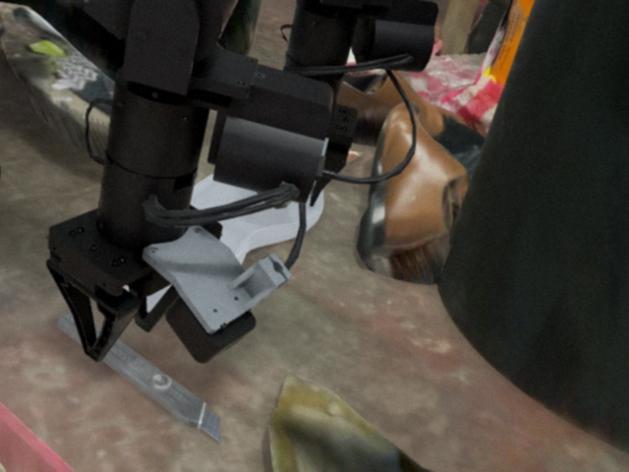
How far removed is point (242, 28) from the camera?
100.2cm

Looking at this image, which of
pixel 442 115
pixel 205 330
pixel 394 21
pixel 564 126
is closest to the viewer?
pixel 205 330

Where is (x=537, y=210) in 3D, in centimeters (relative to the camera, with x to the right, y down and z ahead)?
(17.6, -2.0, 60.1)

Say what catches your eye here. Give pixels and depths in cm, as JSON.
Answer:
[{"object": "silver utility knife", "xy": [183, 403], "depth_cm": 52.8}]

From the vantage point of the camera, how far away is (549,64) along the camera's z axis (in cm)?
58.2

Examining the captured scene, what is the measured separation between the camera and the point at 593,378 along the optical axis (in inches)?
23.68

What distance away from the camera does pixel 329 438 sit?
0.515m

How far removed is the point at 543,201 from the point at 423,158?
0.689ft

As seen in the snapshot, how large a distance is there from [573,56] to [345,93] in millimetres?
413

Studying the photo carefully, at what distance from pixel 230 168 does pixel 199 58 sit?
6.9cm

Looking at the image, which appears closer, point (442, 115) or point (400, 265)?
point (400, 265)

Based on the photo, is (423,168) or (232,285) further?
(423,168)

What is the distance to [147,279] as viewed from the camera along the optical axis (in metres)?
0.469

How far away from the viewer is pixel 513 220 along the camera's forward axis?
2.045 ft

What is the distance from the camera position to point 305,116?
1.399ft

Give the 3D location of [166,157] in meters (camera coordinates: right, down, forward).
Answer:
(-0.086, -0.045, 0.435)

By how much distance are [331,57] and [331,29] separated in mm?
27

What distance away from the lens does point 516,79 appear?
2.071ft
